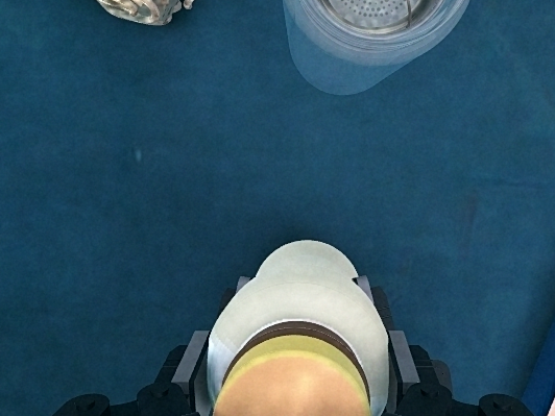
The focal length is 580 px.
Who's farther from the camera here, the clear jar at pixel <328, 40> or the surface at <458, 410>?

Of the clear jar at pixel <328, 40> and the surface at <458, 410>, the camera is farther from the clear jar at pixel <328, 40>.

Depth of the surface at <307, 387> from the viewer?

The surface at <307, 387> lies at roughly 14.0 centimetres from the camera.

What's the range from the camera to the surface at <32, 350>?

Measured from the camera, the surface at <32, 350> is 40.1 centimetres away.

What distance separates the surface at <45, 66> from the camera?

The camera is separated from the surface at <45, 66> by 37.6 centimetres.

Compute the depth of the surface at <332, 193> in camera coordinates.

The surface at <332, 193> lies at roughly 37.8 centimetres from the camera.

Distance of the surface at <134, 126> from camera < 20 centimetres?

no

